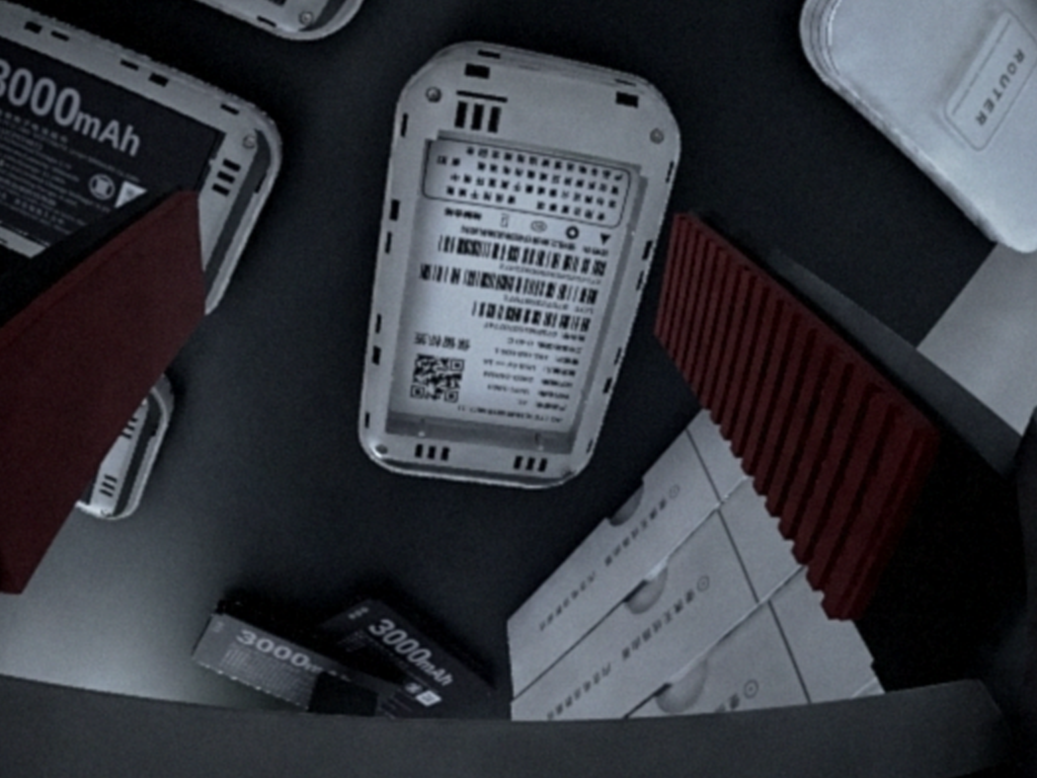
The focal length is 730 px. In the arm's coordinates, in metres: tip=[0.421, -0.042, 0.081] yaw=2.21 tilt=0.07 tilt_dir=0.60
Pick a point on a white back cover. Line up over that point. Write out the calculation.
White back cover: pixel (1006, 72)
Spot straight below the gripper: (433, 179)
Error right in the image: about 0.151 m
Error up in the image: about 0.051 m
Image right, in the arm's axes = (cos(yaw), sin(yaw)) = (cos(2.21), sin(2.21)) = (-0.597, 0.803)
Image up, in the arm's axes = (-sin(yaw), cos(yaw)) = (-0.803, -0.597)
Move = error right * image right + error up * image up = 0.151 * (-0.597, 0.803) + 0.051 * (-0.803, -0.597) = (-0.131, 0.091) m
New position = tip + move = (0.421, -0.042) + (-0.131, 0.091) = (0.290, 0.049) m
Distance to move = sqrt((-0.131)^2 + 0.091^2) = 0.160 m
Already lined up (within 0.02 m)? 0.160 >= 0.02, so no
